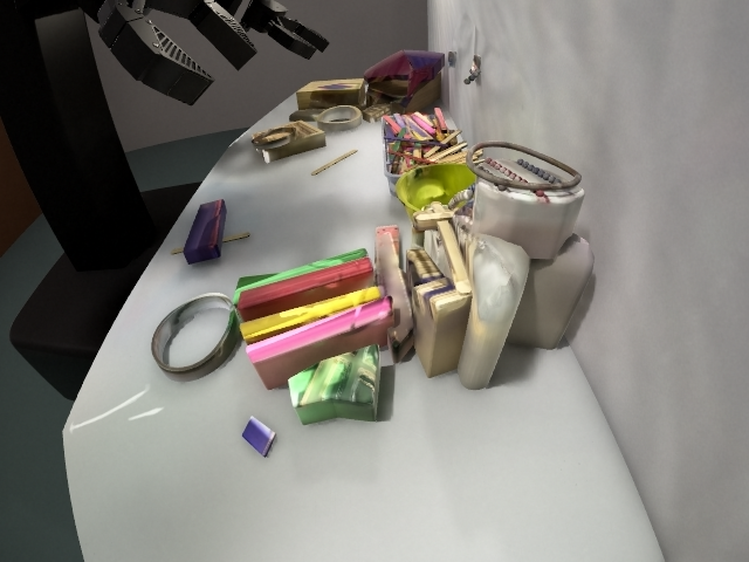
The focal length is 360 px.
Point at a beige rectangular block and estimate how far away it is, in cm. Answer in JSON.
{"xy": [432, 335], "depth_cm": 23.2}
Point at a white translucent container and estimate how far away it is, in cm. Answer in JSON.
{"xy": [530, 264], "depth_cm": 22.6}
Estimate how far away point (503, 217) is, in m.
0.205
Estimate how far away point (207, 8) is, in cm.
23.8
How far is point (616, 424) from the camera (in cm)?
20.8
